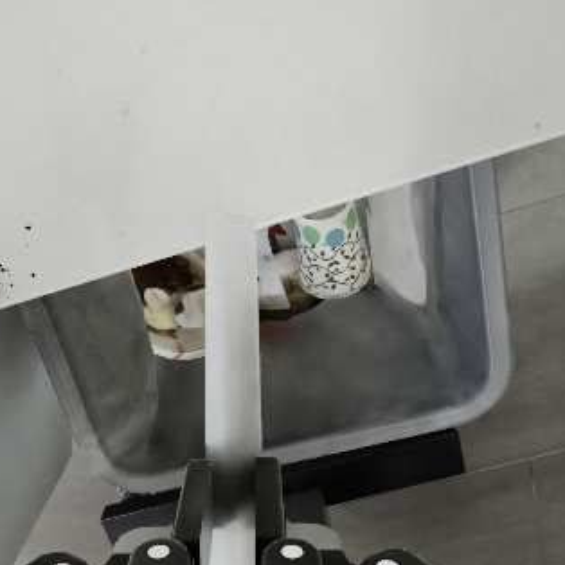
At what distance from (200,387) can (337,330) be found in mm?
173

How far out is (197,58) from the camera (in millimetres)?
207

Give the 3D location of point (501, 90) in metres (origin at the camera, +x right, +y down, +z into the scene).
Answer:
(0.065, -0.055, 0.213)

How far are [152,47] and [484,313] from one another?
0.424m

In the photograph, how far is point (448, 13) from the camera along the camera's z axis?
0.680ft

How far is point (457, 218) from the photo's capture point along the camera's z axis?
57.3 centimetres

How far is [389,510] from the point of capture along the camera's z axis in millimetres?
1237

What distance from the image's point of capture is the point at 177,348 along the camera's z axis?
2.393 feet

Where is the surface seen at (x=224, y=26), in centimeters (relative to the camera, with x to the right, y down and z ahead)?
(-1.7, -7.1, 20.5)

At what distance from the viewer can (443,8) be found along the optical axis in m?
0.207

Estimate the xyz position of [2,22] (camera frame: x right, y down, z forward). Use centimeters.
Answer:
(-8.0, -7.2, 20.2)

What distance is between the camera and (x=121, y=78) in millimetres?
207

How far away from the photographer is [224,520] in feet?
0.551

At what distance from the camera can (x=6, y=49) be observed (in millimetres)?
204

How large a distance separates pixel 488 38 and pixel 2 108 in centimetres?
14.4
